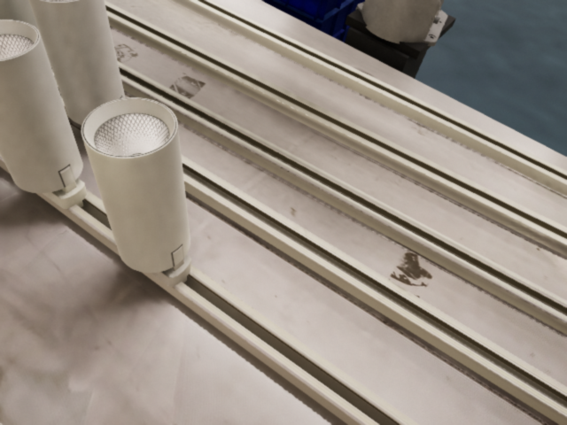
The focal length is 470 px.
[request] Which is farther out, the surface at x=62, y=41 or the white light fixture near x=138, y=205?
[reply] The surface at x=62, y=41
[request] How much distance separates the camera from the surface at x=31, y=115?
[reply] Around 44.8 cm
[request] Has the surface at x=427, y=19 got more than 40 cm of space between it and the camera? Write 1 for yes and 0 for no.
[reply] 1
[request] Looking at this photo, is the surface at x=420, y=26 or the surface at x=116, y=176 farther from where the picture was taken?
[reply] The surface at x=420, y=26
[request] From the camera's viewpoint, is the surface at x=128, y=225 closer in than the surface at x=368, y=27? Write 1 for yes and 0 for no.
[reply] 1
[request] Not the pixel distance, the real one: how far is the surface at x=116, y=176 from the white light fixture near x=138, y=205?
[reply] Around 3.7 cm
